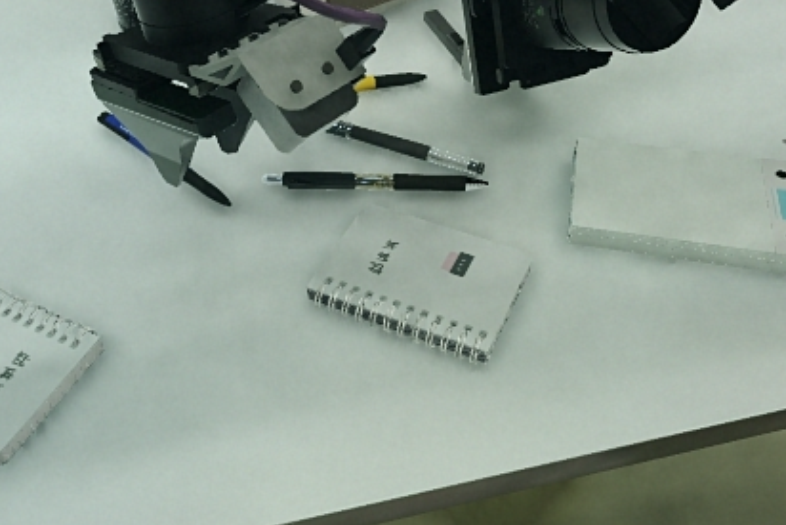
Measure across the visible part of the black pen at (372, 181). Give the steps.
Actual size ≈ 15.1 cm
Endpoints: (261, 179), (488, 184)
Apparent size = √((488 − 261)² + (184 − 179)²) = 227 px
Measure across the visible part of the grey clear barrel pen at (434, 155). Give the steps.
Actual size ≈ 10.1 cm
Endpoints: (349, 131), (484, 169)
Apparent size = √((484 − 349)² + (169 − 131)²) = 140 px
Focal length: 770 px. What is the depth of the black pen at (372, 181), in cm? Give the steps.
Depth = focal length × actual size / apparent size = 770 × 15.1 / 227 = 51.2 cm
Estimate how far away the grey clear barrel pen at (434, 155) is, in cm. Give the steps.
Depth = focal length × actual size / apparent size = 770 × 10.1 / 140 = 55.5 cm
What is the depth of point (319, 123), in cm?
35.6
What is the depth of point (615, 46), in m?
0.407
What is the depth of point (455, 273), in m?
0.453
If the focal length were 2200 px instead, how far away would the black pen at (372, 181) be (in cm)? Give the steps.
Depth = focal length × actual size / apparent size = 2200 × 15.1 / 227 = 146.3 cm
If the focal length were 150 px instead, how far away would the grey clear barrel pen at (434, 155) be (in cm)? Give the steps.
Depth = focal length × actual size / apparent size = 150 × 10.1 / 140 = 10.8 cm
